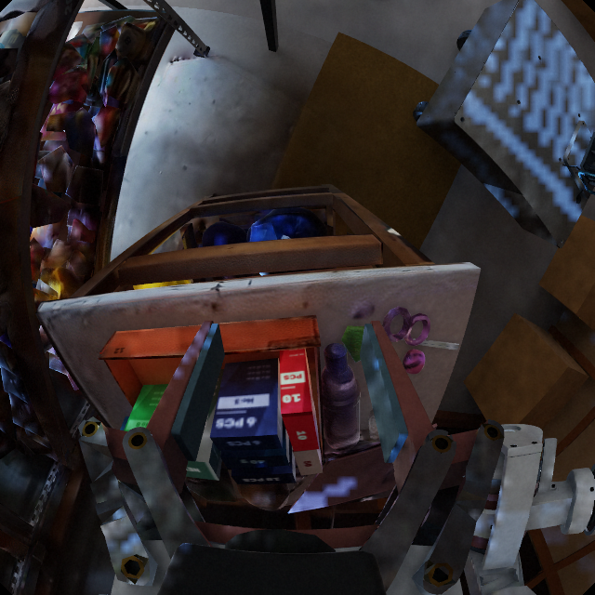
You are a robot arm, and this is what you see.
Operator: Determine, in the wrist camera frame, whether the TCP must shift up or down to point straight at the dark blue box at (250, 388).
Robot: Go down.
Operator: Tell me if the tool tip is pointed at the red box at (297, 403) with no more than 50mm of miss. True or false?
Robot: false
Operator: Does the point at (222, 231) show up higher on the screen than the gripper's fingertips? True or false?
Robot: True.
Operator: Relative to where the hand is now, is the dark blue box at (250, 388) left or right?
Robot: Pretty sure it's left.
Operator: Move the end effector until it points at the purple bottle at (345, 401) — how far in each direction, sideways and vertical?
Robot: Move 50mm right and 138mm down to align with the purple bottle at (345, 401).
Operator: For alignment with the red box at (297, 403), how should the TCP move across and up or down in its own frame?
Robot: In the gripper frame, pointing the fingers straight at the red box at (297, 403) calls for a shift of 2mm right and 75mm down.
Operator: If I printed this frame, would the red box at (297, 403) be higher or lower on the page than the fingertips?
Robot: In the frame, the red box at (297, 403) appears lower than the fingertips.
